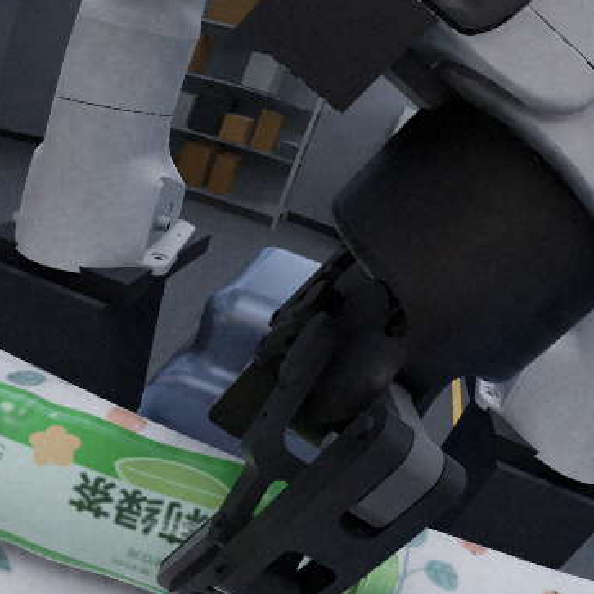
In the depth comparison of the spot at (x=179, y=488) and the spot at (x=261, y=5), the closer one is the spot at (x=261, y=5).
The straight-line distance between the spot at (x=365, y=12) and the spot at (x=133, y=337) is 0.459 meters.
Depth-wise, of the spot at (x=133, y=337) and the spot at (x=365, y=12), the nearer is the spot at (x=365, y=12).
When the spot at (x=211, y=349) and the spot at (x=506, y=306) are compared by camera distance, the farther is the spot at (x=211, y=349).
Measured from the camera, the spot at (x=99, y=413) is 0.273 meters away.
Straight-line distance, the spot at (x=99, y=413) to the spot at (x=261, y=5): 0.255 meters.
